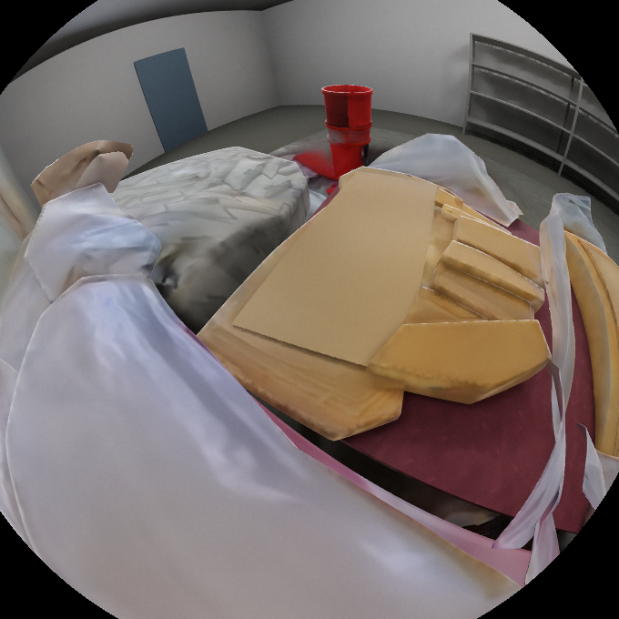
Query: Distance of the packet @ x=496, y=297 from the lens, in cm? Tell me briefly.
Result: About 37.8 centimetres.
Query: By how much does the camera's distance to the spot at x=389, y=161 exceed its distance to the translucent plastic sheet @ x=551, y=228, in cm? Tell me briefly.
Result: Something like 36.5 centimetres.
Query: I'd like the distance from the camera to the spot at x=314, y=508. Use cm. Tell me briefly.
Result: Estimated at 15.2 centimetres.
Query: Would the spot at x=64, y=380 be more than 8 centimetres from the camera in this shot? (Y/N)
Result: Y
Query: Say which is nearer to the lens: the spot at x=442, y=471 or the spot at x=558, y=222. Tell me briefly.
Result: Going with the spot at x=442, y=471.
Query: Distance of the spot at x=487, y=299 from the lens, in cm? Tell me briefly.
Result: 37.9 centimetres or so.
